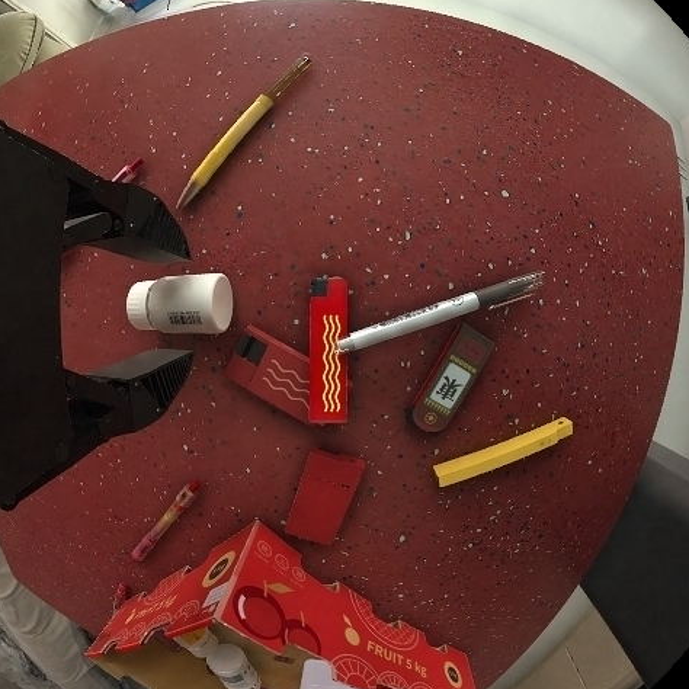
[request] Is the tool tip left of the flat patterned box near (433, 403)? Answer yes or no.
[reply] Yes
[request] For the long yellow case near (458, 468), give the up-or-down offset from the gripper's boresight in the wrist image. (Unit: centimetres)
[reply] Down 9.9 centimeters
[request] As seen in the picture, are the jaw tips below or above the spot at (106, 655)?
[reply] Above
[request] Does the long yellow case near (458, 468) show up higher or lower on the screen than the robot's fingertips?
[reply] Lower
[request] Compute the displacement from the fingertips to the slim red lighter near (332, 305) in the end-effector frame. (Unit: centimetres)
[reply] Right 8.8 centimeters, down 0.1 centimeters and forward 1.0 centimeters
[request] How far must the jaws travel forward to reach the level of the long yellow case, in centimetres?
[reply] 1.0 centimeters
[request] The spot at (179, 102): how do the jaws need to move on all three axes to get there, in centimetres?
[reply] Left 2.3 centimeters, up 15.3 centimeters and forward 2.3 centimeters
